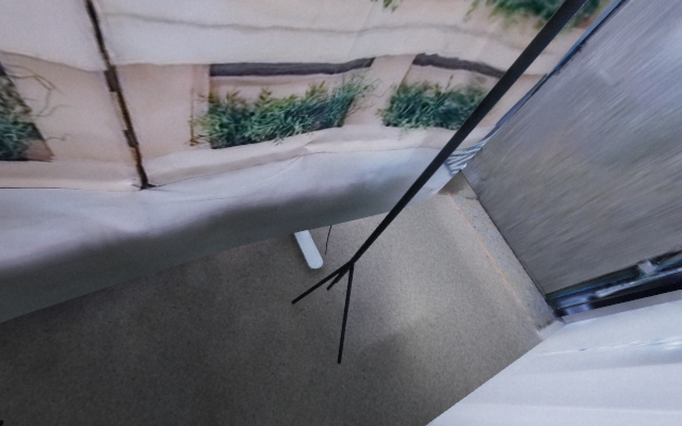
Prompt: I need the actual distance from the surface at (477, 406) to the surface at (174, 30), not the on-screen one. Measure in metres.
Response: 1.47 m

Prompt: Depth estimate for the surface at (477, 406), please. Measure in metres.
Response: 1.20 m

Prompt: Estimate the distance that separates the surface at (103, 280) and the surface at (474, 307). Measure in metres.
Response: 1.58 m

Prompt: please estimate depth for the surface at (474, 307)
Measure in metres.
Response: 1.61 m

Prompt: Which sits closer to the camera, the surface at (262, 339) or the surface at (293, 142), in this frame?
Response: The surface at (293, 142)

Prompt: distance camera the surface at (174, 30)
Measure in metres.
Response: 0.25 m

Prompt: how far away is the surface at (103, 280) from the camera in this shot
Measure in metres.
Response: 0.58 m

